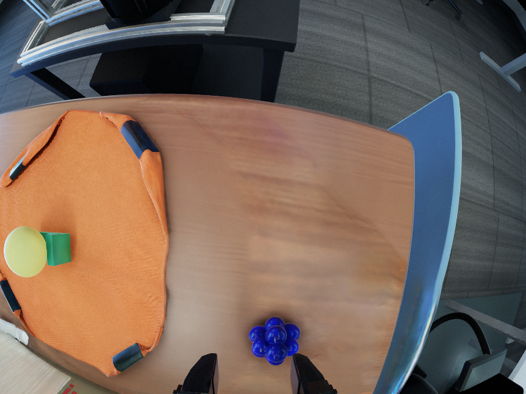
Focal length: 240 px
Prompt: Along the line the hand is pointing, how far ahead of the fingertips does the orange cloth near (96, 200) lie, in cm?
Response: Around 4.8 cm forward.

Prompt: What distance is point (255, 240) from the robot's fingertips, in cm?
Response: About 10.2 cm from point (255, 240).

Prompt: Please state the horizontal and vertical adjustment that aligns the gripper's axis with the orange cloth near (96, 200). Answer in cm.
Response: Move the gripper 15.6 cm to the left and 12.5 cm up.

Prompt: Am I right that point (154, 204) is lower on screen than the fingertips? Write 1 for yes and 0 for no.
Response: 0.

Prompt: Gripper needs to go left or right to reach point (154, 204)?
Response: Left, judging by the image.

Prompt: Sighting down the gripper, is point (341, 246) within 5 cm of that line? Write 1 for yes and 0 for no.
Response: 0

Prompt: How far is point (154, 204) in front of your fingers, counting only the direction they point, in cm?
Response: About 4.3 cm.

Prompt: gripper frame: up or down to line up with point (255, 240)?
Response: In the tool frame, pointing straight at point (255, 240) requires the gripper to move up.

